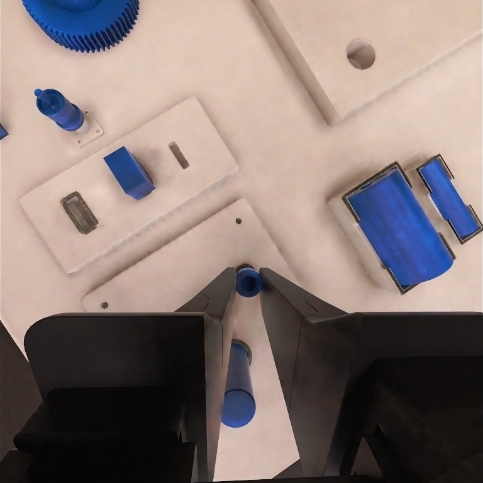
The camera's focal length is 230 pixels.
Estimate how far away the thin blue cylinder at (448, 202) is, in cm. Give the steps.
Physical size ≈ 5.0 cm
Opposite edges: (425, 164), (468, 234)
Size in the image = √((468 − 425)² + (234 − 164)²) = 82 px
Depth = focal length × physical size / size in the image = 230 × 5.0 / 82 = 14.0 cm
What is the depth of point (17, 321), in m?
0.134
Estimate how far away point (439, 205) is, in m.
0.139
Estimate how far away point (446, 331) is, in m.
0.040
